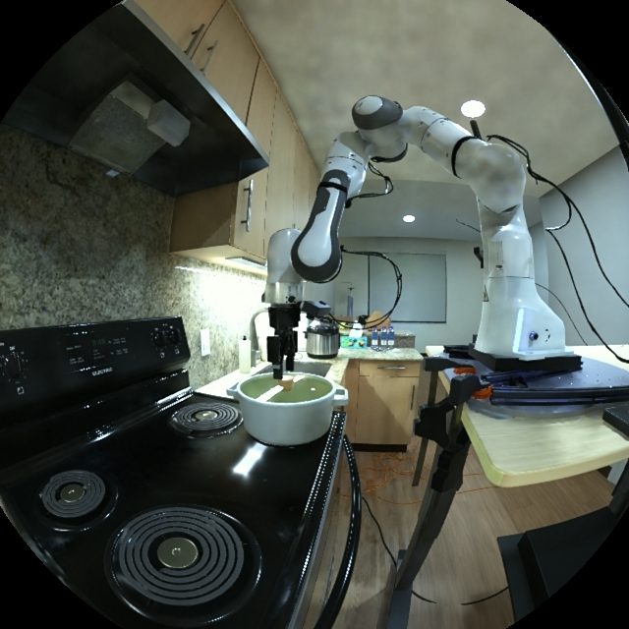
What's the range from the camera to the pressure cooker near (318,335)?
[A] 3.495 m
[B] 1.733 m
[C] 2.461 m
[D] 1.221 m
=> B
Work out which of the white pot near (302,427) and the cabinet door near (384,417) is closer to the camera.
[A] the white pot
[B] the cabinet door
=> A
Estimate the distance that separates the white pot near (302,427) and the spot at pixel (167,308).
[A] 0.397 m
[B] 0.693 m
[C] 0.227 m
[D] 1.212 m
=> B
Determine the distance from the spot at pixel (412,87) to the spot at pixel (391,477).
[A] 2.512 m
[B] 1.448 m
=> A
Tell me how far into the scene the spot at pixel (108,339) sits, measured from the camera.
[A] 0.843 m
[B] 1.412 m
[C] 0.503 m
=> C
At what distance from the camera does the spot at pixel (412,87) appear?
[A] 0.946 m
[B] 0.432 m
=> A
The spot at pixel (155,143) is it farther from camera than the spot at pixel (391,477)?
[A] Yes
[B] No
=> B
